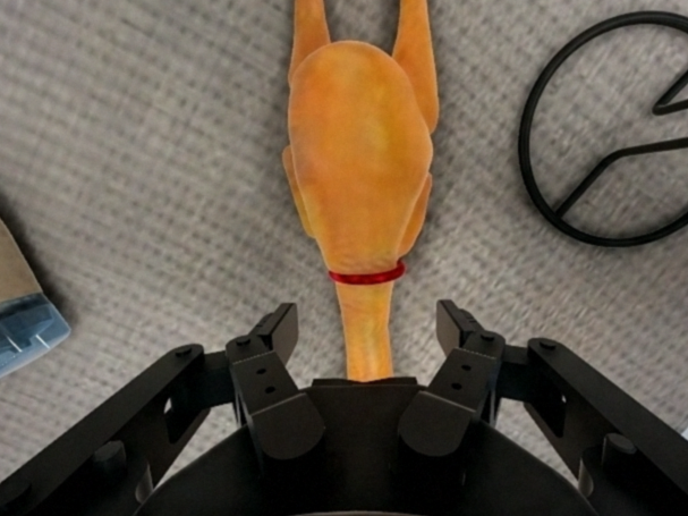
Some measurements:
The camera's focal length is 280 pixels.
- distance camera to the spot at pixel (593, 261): 162 millimeters
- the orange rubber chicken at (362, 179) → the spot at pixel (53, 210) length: 201 millimeters
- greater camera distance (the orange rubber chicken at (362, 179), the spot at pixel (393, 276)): the spot at pixel (393, 276)
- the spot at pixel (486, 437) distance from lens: 61 millimeters
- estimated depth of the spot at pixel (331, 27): 149 millimeters
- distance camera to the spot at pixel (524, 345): 179 millimeters
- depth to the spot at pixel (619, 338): 172 millimeters
